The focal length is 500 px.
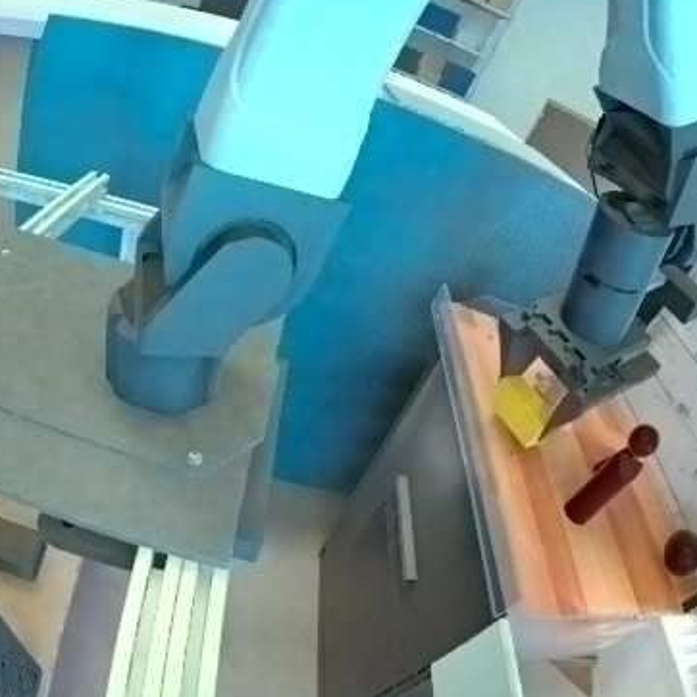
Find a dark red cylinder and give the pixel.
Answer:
(592,503)

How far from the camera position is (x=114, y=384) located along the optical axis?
22.4 centimetres

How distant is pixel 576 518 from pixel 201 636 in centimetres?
31.9

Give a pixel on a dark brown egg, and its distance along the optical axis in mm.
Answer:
(678, 561), 335 mm

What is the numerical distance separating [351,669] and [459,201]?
614mm

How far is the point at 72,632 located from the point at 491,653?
2.132 ft

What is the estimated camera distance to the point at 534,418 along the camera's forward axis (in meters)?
0.393

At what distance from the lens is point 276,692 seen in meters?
0.636

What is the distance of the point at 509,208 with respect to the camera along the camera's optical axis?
1.981 feet

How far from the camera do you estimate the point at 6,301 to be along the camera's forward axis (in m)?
0.243

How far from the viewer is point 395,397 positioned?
81.0 centimetres

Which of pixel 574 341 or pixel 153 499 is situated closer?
pixel 153 499

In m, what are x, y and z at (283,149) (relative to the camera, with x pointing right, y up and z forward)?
(-0.023, 0.068, 0.161)

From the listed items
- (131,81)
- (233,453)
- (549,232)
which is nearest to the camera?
(233,453)

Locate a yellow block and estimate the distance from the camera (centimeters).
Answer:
[528,414], 39.8 centimeters

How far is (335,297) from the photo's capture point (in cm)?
67.5

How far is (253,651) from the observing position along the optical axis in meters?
0.678

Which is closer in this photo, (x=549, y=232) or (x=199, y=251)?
(x=199, y=251)

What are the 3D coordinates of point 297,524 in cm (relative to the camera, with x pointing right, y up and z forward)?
(-10.1, -33.1, 90.0)

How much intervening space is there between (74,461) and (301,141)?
161mm
